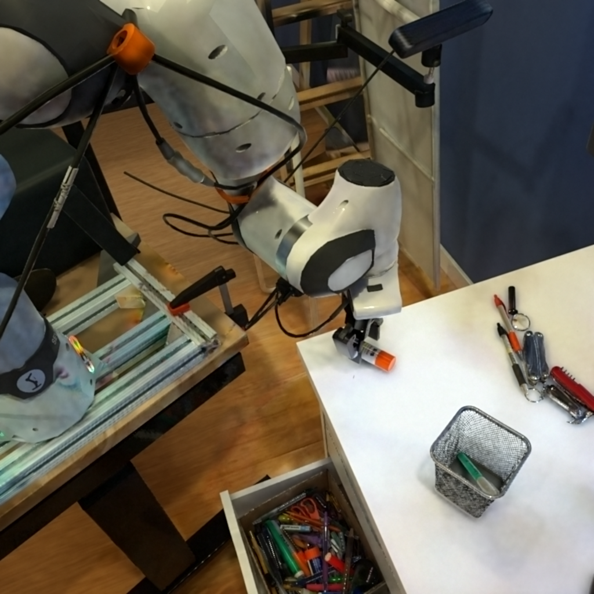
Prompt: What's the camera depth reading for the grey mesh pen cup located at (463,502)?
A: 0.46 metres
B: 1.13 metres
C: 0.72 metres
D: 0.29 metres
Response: C

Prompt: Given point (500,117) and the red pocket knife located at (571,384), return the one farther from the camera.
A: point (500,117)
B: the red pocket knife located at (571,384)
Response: A

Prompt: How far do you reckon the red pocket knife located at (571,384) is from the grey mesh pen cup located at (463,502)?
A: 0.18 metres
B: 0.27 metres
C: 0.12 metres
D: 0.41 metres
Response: B

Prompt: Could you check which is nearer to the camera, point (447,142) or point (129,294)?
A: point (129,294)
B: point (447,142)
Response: A

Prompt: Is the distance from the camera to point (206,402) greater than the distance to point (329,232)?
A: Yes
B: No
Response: A

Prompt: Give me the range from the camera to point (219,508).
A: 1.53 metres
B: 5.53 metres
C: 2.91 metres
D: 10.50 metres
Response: A

